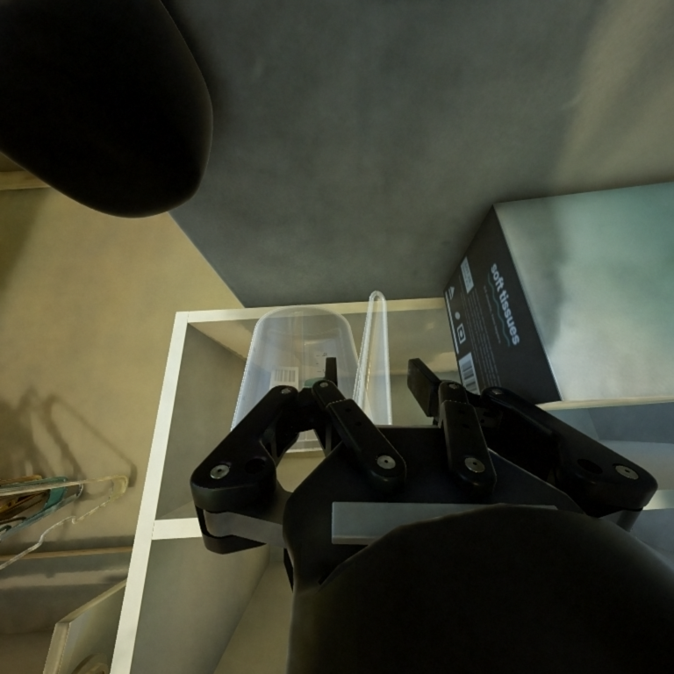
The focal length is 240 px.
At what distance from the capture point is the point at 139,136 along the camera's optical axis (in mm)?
63

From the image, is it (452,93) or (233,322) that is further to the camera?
(233,322)

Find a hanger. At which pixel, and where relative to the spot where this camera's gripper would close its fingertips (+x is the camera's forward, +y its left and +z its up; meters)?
(73, 497), offset (0.363, 0.601, -0.328)

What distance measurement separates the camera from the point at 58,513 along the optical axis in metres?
0.542

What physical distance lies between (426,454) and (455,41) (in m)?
0.140

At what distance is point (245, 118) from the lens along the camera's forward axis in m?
0.100

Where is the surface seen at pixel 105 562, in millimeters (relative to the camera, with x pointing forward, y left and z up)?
(492, 464, -454)

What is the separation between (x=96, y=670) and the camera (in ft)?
0.983

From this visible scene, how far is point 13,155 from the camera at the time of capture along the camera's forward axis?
0.065m

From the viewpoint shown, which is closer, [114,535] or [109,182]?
[109,182]

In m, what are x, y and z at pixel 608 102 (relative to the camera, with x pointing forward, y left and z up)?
(0.101, -0.112, 0.097)

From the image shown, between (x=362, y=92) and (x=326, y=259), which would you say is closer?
(x=362, y=92)

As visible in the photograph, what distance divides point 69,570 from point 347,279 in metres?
0.797

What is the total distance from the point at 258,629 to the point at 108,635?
0.211 metres

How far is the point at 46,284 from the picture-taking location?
0.738 meters

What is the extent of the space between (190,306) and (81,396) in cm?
34.1

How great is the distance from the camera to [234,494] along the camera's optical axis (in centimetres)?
6.9

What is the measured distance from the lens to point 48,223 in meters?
0.817
